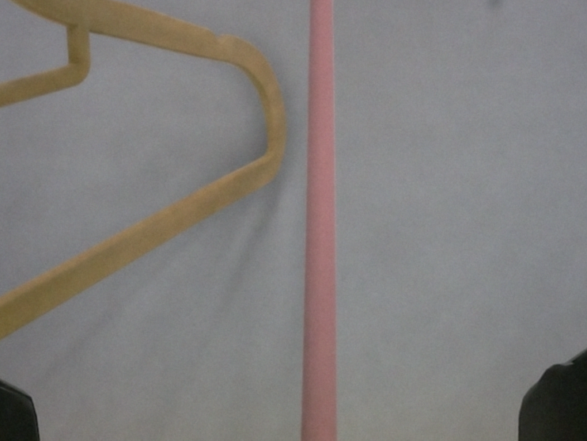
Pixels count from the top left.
In this image, the depth of the pink hanger at (325, 268) is roughly 12.6 centimetres.
With respect to the fingers, the point at (490, 368) is located on the right.
For the fingers to line up with the pink hanger at (325, 268), the hand should shift 0.6 centimetres to the right.
